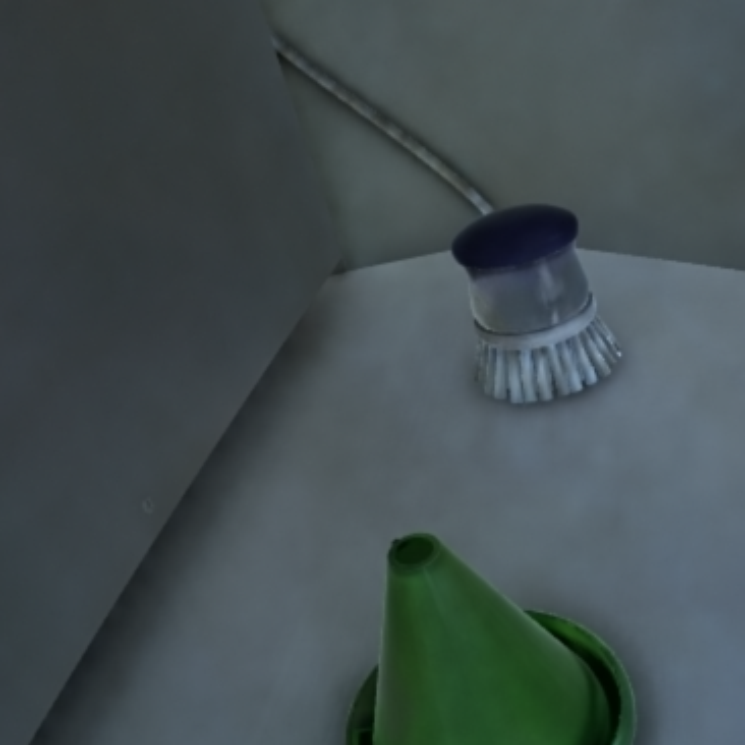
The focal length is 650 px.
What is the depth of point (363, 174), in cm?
49.9
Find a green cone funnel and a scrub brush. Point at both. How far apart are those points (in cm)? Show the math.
Green cone funnel: at (430, 729), depth ≈ 10.8 cm
Scrub brush: at (532, 338), depth ≈ 26.9 cm
Difference across the image ≈ 8.6 cm
Depth difference = 26.9 − 10.8 = 16.1 cm
Total distance = √(difference across the image² + depth difference²) = √(8.6² + 16.1²) = 18.3 cm
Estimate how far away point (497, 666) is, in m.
0.11
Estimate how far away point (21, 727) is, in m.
0.13
